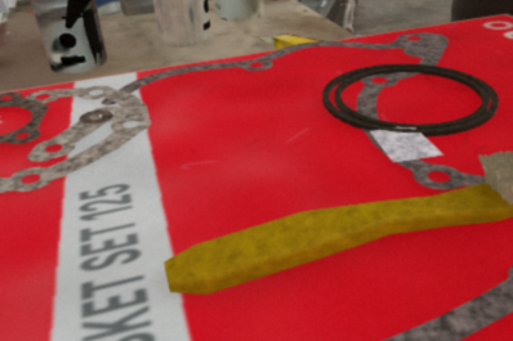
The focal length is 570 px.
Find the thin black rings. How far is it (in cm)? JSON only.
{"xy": [347, 108], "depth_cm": 21.2}
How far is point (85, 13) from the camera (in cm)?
52.3
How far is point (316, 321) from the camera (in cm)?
12.4
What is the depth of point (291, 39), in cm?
53.5
